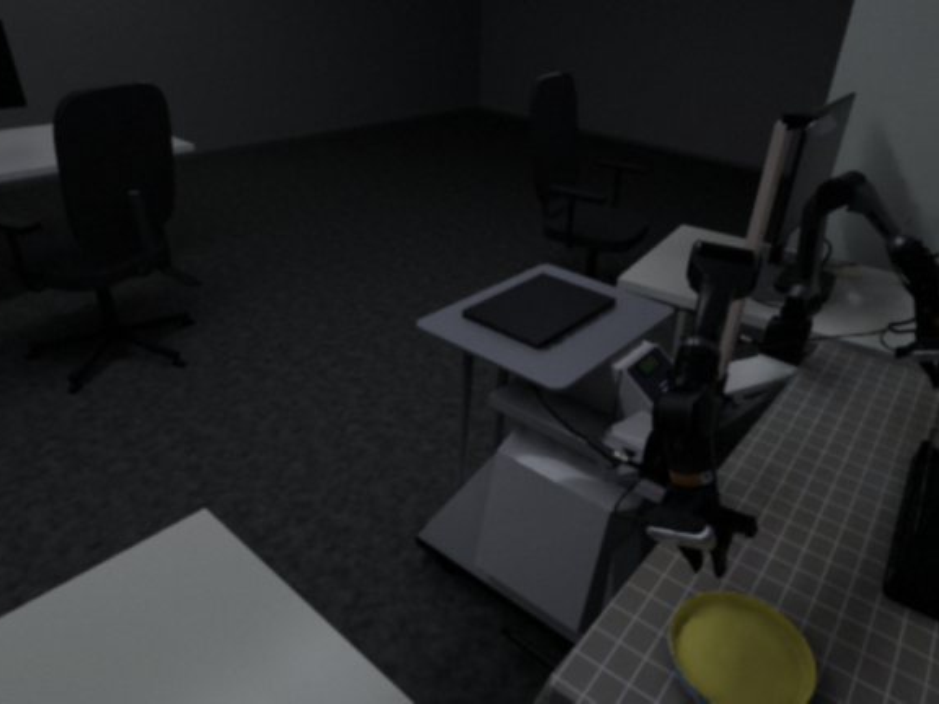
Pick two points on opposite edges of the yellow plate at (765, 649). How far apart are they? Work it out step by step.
Physical size: about 18.2 cm
Edge pixels: (670, 647), (809, 647)
Apparent size = 809 - 670 = 139 px
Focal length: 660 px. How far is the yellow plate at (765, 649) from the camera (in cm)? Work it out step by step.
Distance = focal length * physical size / apparent size = 660 * 18.2 / 139 = 86.4 cm
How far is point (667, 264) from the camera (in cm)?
207.5
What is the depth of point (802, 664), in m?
0.858
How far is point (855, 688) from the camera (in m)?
0.855
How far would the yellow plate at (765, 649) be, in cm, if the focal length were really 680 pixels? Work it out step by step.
Distance = focal length * physical size / apparent size = 680 * 18.2 / 139 = 89.0 cm
